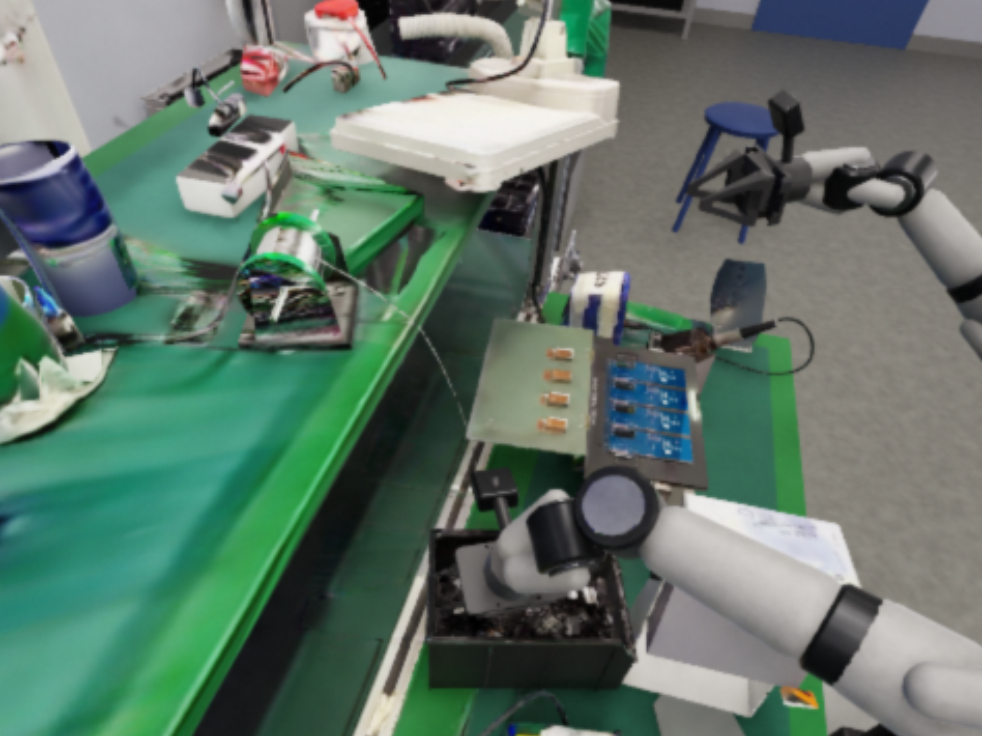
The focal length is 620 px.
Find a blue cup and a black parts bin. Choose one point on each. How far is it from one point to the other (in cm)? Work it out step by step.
Blue cup: pixel (83, 278), depth ~ 49.1 cm
Black parts bin: pixel (587, 654), depth ~ 61.6 cm
Gap across the image ~ 54.0 cm
Depth gap = 61.6 - 49.1 = 12.5 cm
Total distance = sqrt(gap across the image**2 + depth gap**2) = sqrt(54.0**2 + 12.5**2) = 55.4 cm
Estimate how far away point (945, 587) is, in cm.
167.0
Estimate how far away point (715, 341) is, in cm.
93.8
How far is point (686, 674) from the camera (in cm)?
69.9
